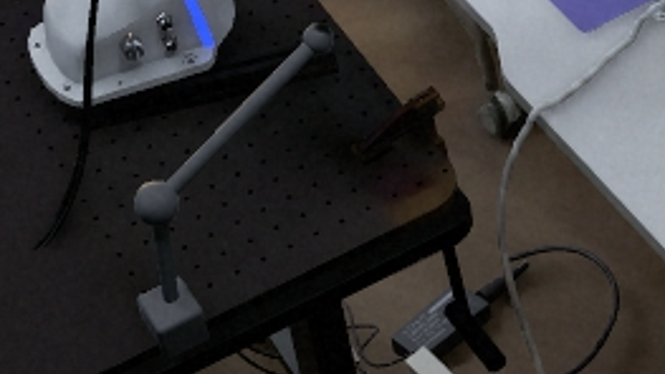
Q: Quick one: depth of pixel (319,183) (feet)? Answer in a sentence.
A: I'd say 8.4 ft.
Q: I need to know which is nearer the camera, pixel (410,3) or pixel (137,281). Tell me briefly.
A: Going with pixel (137,281).
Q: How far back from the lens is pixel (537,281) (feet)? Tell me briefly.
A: 11.3 ft.
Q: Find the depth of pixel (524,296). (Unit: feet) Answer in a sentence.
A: It's roughly 11.3 ft from the lens.
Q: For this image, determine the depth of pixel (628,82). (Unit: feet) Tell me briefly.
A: Depth: 8.7 ft.
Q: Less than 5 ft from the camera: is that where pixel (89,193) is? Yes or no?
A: No.
